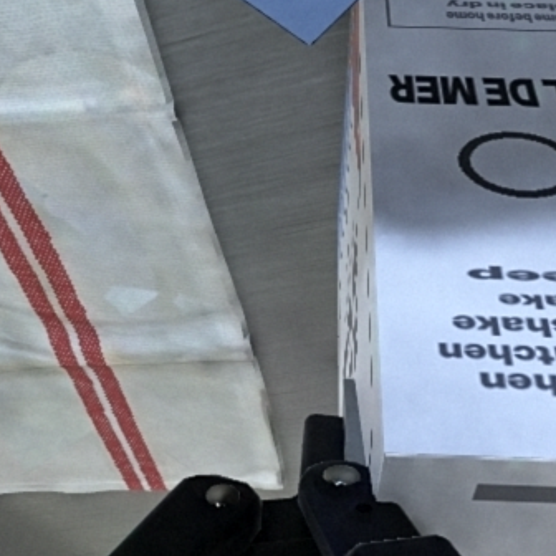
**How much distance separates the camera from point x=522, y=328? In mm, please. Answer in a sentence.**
Relative to the camera, point x=522, y=328 sits at a depth of 118 mm.

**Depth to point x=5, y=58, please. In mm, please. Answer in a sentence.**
The camera is separated from point x=5, y=58 by 287 mm.

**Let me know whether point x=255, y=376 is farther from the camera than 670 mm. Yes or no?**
no

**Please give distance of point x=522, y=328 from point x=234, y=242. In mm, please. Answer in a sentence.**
The estimated distance from point x=234, y=242 to point x=522, y=328 is 236 mm.

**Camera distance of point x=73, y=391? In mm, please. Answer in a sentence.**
Measured from the camera, point x=73, y=391 is 425 mm away.

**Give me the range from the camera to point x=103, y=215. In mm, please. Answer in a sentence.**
The camera depth at point x=103, y=215 is 338 mm.

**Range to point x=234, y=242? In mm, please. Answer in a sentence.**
By my estimate, point x=234, y=242 is 346 mm from the camera.

